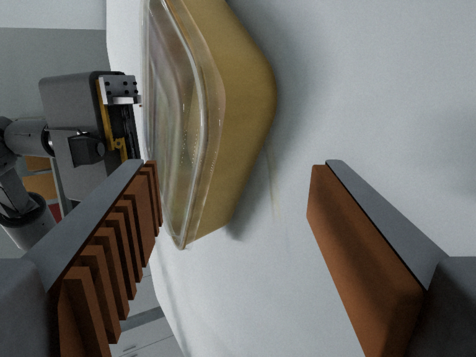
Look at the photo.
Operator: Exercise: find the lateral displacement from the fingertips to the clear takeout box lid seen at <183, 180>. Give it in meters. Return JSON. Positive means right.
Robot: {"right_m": -0.027}
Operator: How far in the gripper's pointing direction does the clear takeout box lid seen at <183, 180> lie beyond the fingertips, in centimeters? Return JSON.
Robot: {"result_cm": 8.7}
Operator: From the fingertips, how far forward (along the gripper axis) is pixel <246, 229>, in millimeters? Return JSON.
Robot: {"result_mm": 108}
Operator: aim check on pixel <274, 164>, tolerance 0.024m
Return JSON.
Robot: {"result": false}
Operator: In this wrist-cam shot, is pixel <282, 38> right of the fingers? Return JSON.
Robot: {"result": true}
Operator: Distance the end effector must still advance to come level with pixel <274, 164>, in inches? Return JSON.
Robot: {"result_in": 3.2}
